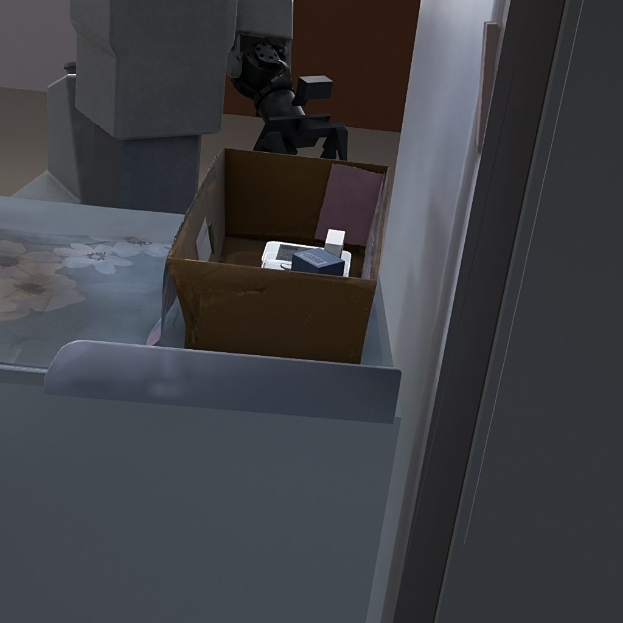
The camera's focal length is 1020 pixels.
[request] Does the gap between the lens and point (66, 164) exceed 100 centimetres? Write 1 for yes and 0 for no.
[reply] 1
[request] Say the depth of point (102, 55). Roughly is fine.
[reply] 138 centimetres
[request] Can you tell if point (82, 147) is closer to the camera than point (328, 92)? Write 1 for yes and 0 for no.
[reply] 0
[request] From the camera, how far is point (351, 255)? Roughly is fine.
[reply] 112 centimetres
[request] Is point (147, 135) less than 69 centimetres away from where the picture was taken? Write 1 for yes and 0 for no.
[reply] 0
